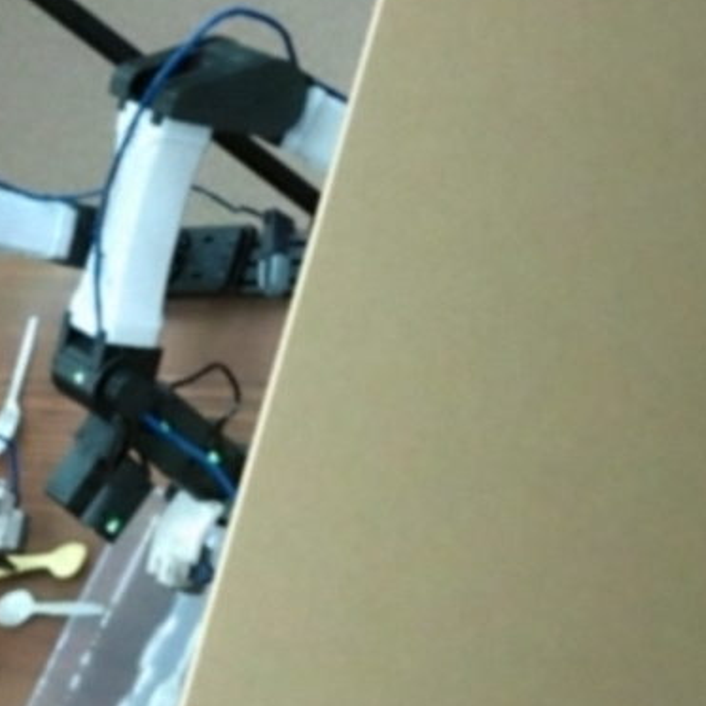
The spot at pixel x=284, y=633 and the spot at pixel x=661, y=691 differ in depth, and the closer of them is the spot at pixel x=284, y=633.
The spot at pixel x=89, y=370 and the spot at pixel x=652, y=332 differ in depth, and the closer of them is the spot at pixel x=652, y=332.
The z-distance from the camera to the spot at pixel x=449, y=311 is 1.33 m.
The direct distance between the spot at pixel x=593, y=229 and the spot at pixel x=449, y=311 works out to 0.13 m.
The spot at pixel x=368, y=95 lies at roughly 1.29 m from the camera.
